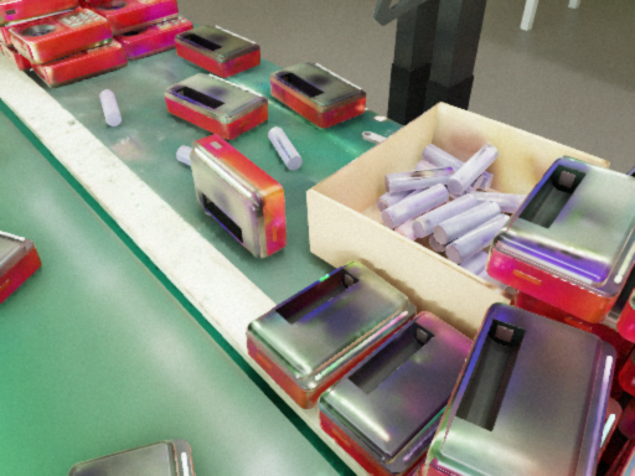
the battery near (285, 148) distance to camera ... 23.7 inches
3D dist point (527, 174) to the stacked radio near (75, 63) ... 23.1 inches
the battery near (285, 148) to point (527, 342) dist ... 14.5 inches
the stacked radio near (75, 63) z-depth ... 29.2 inches
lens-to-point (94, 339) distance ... 17.3 inches
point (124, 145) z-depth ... 25.2 inches
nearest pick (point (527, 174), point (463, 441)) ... Point (463, 441)
